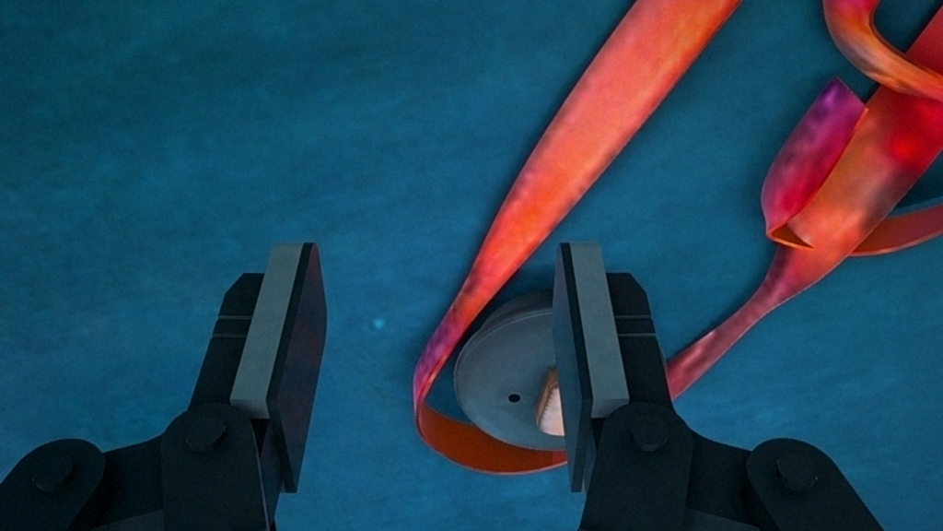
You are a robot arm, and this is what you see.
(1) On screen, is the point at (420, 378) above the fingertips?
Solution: No
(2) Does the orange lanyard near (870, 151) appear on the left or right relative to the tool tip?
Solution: Right
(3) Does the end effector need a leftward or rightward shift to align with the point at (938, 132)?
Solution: Right
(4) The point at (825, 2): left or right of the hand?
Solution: Right
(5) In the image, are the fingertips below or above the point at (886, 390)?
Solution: Above
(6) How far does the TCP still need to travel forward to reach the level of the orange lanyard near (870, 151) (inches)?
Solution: 2.9 inches
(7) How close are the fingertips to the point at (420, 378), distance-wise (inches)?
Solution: 4.7 inches
